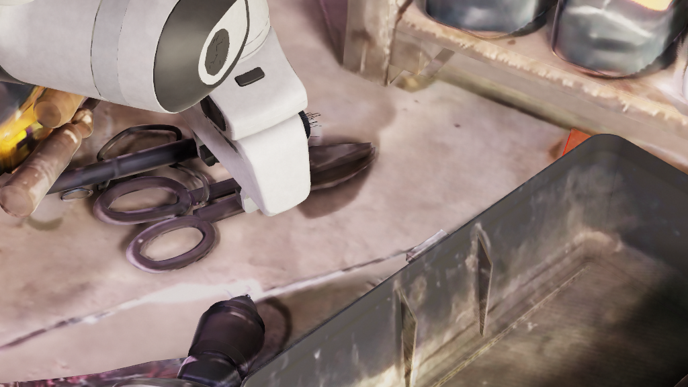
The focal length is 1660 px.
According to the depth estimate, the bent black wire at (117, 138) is 1.36m from the camera.
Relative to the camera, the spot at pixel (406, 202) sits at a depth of 1.35m.
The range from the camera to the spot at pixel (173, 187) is 1.33m.
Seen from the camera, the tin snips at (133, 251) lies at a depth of 1.27m.
